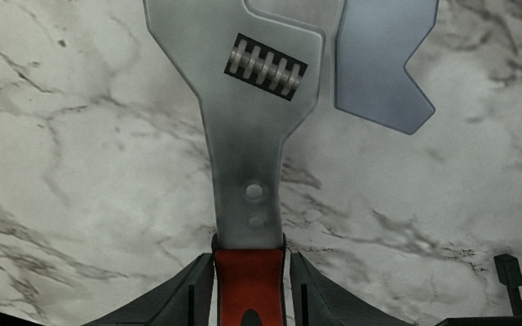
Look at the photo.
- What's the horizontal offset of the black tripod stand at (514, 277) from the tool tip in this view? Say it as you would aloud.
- Right: seventeen centimetres.
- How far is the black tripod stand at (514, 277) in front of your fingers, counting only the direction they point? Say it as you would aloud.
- Three centimetres.
